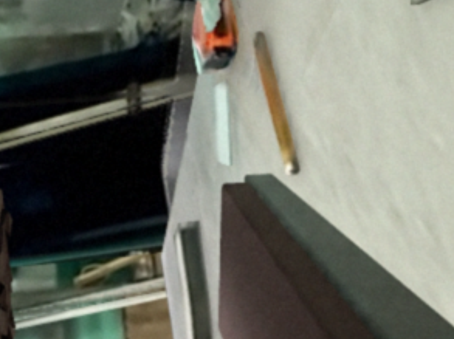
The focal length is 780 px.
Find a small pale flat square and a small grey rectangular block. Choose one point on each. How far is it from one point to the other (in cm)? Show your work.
Small pale flat square: at (222, 107), depth: about 85.5 cm
Small grey rectangular block: at (196, 270), depth: about 105.6 cm
Offset in the image plane: about 17.9 cm
Depth offset = 105.6 - 85.5 = 20.1 cm
Total distance = sqrt(offset in the image plane^2 + depth offset^2) = sqrt(17.9^2 + 20.1^2) = 26.9 cm
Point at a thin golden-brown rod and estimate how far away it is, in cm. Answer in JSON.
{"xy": [287, 147], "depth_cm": 62.2}
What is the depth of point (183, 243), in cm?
106.2
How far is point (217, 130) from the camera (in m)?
0.889
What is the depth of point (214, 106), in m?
0.893
